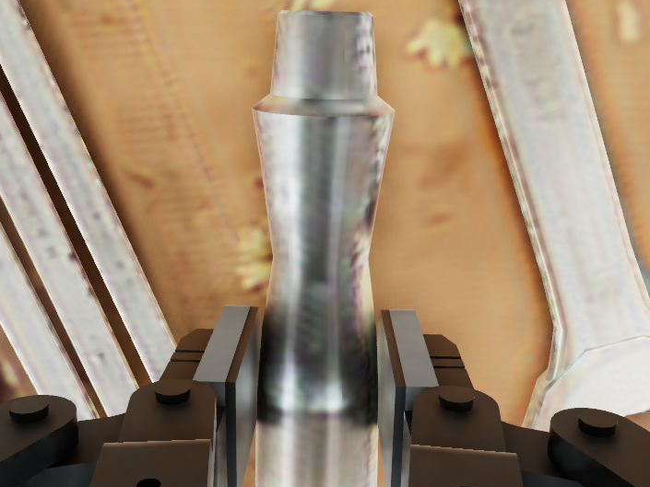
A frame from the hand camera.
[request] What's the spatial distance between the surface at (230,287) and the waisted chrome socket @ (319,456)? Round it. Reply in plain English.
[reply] The straight-line distance between the surface at (230,287) and the waisted chrome socket @ (319,456) is 5 centimeters.
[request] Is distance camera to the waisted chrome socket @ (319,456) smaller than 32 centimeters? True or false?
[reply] True.
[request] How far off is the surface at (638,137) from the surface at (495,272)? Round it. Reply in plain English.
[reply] The real-world distance between the surface at (495,272) and the surface at (638,137) is approximately 4 centimeters.
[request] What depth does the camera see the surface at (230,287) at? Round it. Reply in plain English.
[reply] From the lens, the surface at (230,287) is about 18 centimeters away.
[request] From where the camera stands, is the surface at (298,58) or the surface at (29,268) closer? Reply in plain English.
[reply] Of the surface at (29,268) and the surface at (298,58), the one nearer the lens is the surface at (298,58).
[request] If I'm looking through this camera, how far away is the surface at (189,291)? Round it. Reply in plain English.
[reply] The surface at (189,291) has a depth from the camera of 18 centimeters.
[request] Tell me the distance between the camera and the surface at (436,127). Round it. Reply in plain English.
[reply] In this image, the depth of the surface at (436,127) is roughly 17 centimeters.
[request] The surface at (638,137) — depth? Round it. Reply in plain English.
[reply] The camera is separated from the surface at (638,137) by 17 centimeters.
